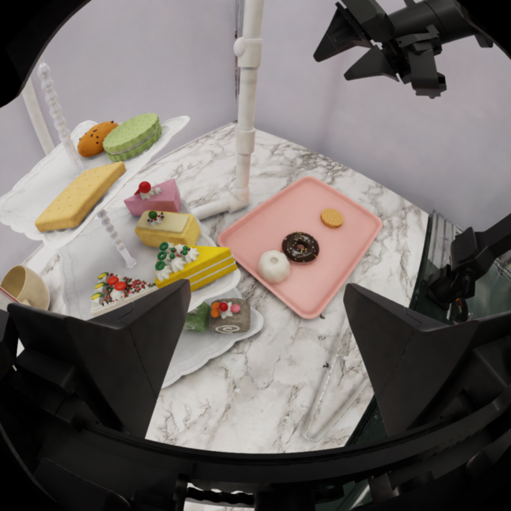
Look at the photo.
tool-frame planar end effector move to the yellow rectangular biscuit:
Left by 10.4 centimeters, up by 5.3 centimeters.
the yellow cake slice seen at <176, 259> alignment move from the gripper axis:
Left by 7.4 centimeters, down by 1.6 centimeters.
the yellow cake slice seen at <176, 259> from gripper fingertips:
11.0 centimeters.
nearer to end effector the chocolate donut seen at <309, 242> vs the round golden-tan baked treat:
The chocolate donut.
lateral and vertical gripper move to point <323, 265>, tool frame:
Right by 11.3 centimeters, down by 10.8 centimeters.
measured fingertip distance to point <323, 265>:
31.9 centimeters.
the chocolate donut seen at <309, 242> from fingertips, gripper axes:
Right by 8.7 centimeters, down by 7.0 centimeters, forward by 29.5 centimeters.
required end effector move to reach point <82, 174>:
Left by 12.1 centimeters, up by 6.3 centimeters, forward by 3.2 centimeters.
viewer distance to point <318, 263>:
40.9 centimeters.
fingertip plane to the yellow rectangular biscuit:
0.9 centimeters.
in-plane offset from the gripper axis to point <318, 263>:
Right by 10.5 centimeters, down by 10.6 centimeters.
